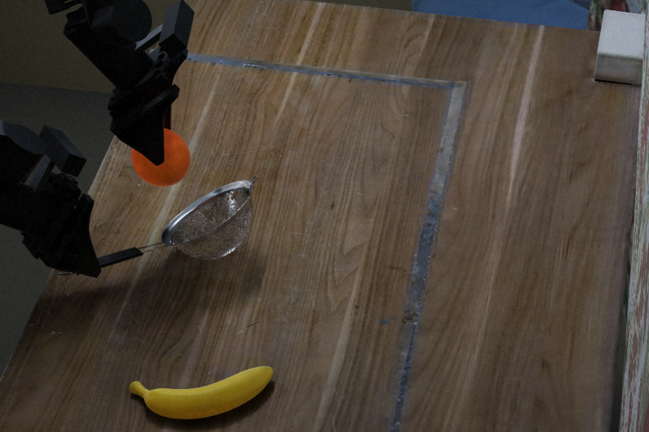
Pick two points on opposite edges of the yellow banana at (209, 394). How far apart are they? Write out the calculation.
Physical size: about 14.3 cm
Edge pixels: (145, 402), (263, 388)
Size in pixels = sqrt((263 - 145)^2 + (402 - 388)^2) = 119 px
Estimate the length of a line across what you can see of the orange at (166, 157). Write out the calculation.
Physical size: about 7.2 cm
Edge pixels: (139, 175), (186, 145)
Size in pixels = sqrt((186 - 139)^2 + (175 - 145)^2) = 56 px
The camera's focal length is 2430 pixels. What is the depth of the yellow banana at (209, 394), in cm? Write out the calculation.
Depth = focal length * physical size / size in pixels = 2430 * 14.3 / 119 = 292.0 cm
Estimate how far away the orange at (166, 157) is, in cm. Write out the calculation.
Depth = focal length * physical size / size in pixels = 2430 * 7.2 / 56 = 312.4 cm
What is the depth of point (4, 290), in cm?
462.3
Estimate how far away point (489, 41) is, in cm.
370.1
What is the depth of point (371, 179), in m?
3.36
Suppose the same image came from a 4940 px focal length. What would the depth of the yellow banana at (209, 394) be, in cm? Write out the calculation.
Depth = focal length * physical size / size in pixels = 4940 * 14.3 / 119 = 593.6 cm
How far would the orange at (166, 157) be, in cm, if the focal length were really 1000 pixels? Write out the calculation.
Depth = focal length * physical size / size in pixels = 1000 * 7.2 / 56 = 128.6 cm
